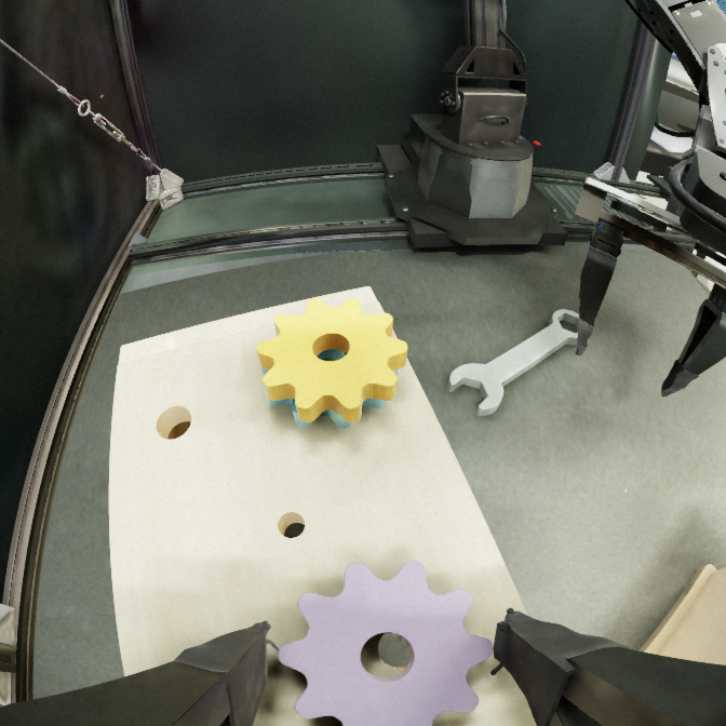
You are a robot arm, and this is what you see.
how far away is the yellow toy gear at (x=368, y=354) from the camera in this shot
5.5 in.
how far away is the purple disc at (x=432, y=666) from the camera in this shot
3.1 in.
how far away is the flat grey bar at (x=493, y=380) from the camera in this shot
11.9 in.
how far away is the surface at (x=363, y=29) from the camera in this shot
16.4 in.
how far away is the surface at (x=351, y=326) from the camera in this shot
5.9 in.
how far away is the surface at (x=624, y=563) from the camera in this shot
8.4 in.
